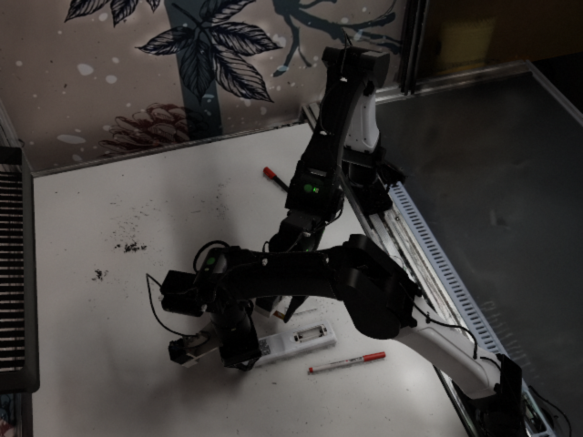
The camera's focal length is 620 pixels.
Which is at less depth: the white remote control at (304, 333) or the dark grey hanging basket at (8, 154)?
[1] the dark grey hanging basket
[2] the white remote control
1
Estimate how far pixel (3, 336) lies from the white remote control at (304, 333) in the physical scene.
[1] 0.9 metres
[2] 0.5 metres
2
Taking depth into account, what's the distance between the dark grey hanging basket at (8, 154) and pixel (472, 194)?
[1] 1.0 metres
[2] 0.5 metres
1
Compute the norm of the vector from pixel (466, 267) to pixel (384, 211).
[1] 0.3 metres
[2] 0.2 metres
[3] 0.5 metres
2
